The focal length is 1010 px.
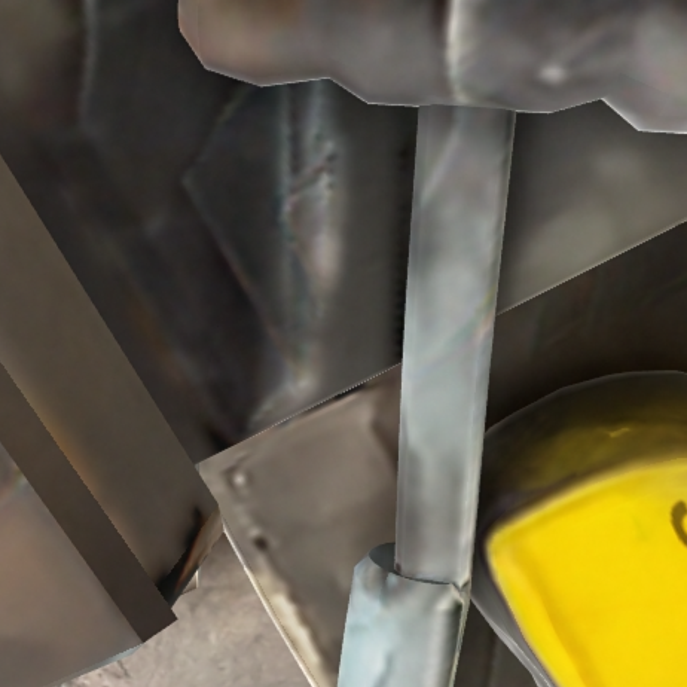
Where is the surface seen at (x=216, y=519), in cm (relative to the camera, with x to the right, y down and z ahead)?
(-2.4, 3.3, 18.8)

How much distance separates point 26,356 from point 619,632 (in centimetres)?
12.6

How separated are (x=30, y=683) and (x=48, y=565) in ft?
0.074

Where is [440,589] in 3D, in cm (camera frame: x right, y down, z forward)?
(1.8, 4.6, 18.7)

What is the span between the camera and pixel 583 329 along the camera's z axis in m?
0.223

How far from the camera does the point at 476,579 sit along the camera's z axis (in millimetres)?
202

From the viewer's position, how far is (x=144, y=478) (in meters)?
0.173

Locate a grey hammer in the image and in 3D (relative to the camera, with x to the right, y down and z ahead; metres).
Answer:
(460,40), at (0.016, -0.041, 0.138)

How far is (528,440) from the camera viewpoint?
20.8 centimetres

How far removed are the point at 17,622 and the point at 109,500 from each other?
2.3cm

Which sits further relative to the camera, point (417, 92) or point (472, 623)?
point (472, 623)

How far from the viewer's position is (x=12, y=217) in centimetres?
16.5

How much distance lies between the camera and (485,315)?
6.46 inches

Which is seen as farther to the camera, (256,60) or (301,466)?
(301,466)

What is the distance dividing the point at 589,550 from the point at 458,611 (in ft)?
0.093

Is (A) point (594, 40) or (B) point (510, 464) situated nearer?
(A) point (594, 40)

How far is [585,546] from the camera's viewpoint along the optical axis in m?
0.194

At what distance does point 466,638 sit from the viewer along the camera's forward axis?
248 millimetres
